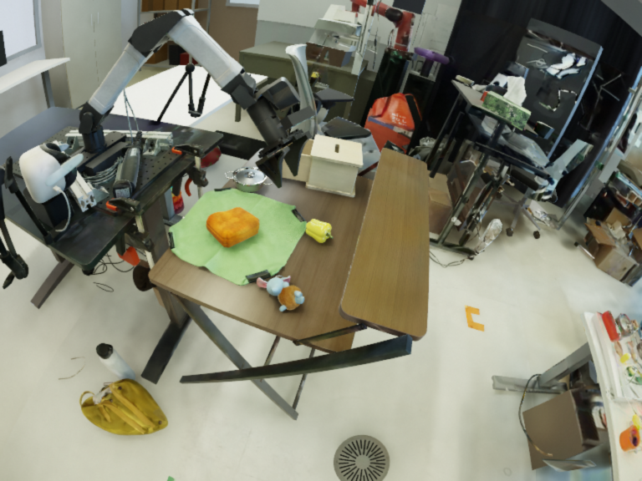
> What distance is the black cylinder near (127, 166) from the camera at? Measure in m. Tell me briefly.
Close to 0.622 m.
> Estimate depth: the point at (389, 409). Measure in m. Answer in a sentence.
The point at (389, 409) sits about 1.126 m away.
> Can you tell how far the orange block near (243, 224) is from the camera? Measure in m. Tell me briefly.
0.670 m or so.
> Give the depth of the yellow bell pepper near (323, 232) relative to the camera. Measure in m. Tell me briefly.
About 0.716 m from the camera.
